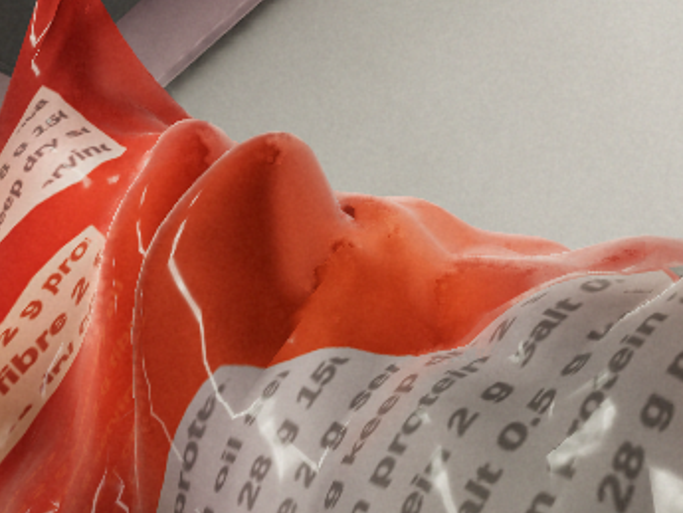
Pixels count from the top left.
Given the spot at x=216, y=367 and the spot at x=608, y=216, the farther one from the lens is the spot at x=608, y=216.
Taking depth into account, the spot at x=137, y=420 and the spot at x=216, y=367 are 1.0 cm apart.
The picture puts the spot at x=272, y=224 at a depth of 18.0 cm.
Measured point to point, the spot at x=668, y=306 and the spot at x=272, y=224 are 3.5 cm apart.
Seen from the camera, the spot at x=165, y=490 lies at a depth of 17.6 cm.
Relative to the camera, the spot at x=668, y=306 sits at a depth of 16.4 cm.
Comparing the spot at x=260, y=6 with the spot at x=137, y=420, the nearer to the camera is the spot at x=137, y=420.
